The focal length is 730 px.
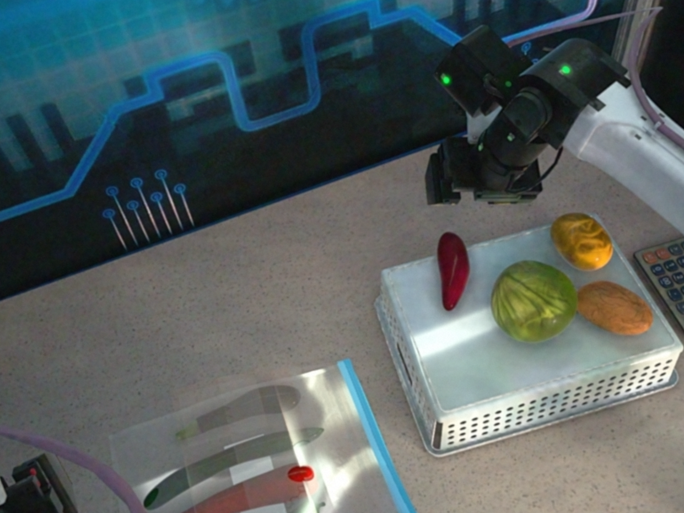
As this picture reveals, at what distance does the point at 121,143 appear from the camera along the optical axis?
999mm

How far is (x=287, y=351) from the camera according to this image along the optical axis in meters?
1.007

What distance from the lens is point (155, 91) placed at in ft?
3.149

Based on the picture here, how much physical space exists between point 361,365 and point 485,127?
374 mm

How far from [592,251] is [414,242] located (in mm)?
287

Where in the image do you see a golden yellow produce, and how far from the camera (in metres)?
(580, 251), 0.901 metres

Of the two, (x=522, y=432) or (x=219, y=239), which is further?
(x=219, y=239)

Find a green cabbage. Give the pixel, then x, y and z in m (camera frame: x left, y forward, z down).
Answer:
(516, 303), at (-0.200, 0.834, 0.054)

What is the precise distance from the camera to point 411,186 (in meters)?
1.172

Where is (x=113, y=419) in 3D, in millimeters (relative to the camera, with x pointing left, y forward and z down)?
(304, 969, 216)

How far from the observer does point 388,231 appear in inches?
44.09

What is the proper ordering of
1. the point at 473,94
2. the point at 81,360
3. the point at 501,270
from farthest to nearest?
the point at 81,360 → the point at 501,270 → the point at 473,94

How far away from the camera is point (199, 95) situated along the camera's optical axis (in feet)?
3.249

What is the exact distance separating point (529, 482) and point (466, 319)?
212mm

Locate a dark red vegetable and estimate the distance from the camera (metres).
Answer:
(448, 260), 0.926 metres

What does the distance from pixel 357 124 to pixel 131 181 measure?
0.356 meters

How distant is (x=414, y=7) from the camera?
102.3cm

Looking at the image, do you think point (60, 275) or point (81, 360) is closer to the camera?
point (81, 360)

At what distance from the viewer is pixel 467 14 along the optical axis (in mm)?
1069

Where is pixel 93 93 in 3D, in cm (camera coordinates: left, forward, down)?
(31.6, 92.8, -20.7)

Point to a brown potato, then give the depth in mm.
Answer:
(600, 309), 860 mm
